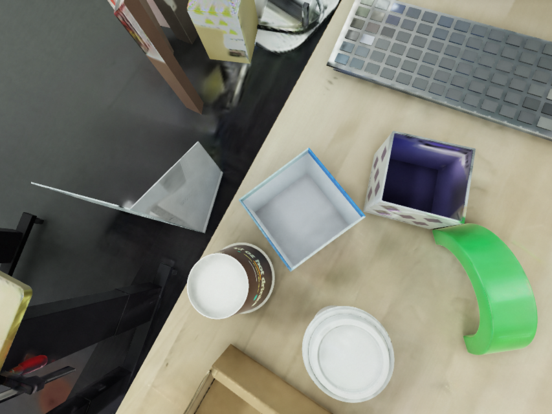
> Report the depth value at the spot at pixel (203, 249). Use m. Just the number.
1.281
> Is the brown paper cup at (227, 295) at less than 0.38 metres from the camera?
yes
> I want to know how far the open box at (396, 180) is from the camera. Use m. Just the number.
0.384
